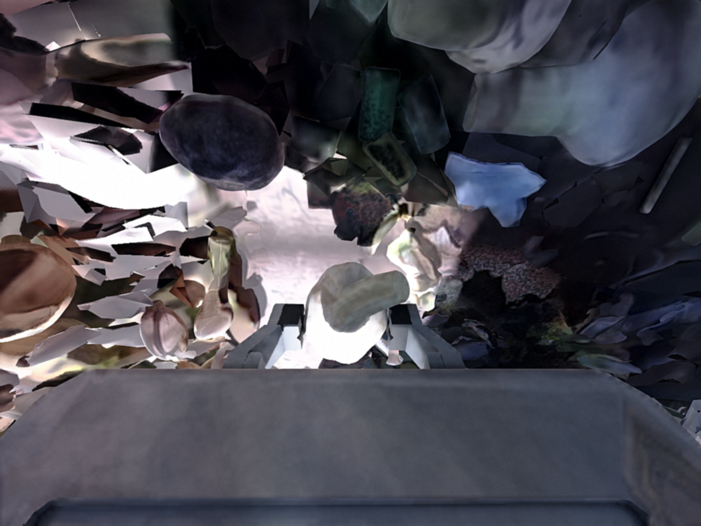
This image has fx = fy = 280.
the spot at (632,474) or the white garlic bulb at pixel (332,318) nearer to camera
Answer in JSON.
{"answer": "spot at (632,474)"}
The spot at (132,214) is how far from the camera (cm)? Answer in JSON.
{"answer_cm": 15.6}
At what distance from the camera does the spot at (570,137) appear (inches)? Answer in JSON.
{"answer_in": 5.2}
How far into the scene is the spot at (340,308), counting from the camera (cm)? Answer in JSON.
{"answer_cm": 11.5}
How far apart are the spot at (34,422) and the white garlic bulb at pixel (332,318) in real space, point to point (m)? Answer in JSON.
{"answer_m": 0.098}
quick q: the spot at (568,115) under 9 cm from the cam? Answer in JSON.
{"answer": false}
